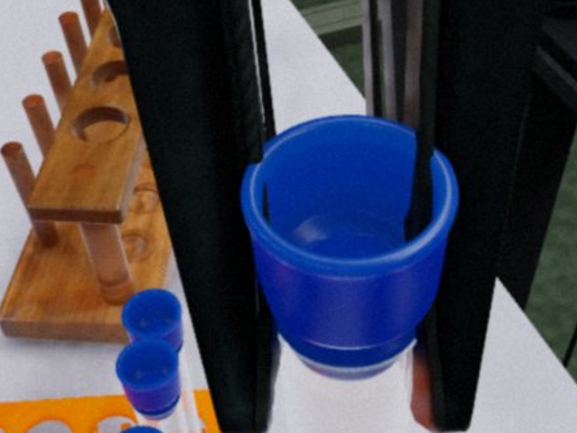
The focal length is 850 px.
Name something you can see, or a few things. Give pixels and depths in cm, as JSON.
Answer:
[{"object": "clear test tube", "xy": [369, 412], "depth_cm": 7.6}]

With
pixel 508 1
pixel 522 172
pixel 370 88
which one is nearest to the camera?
pixel 508 1

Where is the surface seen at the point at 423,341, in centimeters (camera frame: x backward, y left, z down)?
(-6.8, -1.1, 1.0)

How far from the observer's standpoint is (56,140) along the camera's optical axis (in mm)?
323

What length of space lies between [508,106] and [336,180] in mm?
16

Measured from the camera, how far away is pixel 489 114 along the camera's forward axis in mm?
64

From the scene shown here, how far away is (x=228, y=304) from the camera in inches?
2.67

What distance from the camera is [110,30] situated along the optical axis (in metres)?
0.371

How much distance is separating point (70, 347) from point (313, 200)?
30.5 cm

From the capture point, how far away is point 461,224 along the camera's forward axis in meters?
0.066

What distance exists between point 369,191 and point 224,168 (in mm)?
14

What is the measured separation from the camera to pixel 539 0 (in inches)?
2.44

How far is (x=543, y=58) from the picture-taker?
0.471m

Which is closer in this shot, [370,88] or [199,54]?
[199,54]

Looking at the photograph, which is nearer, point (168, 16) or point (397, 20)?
point (168, 16)

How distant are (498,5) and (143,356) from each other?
0.582ft

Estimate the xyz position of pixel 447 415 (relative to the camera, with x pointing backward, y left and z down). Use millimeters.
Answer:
(-70, -13, 16)

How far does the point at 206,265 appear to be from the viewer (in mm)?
67
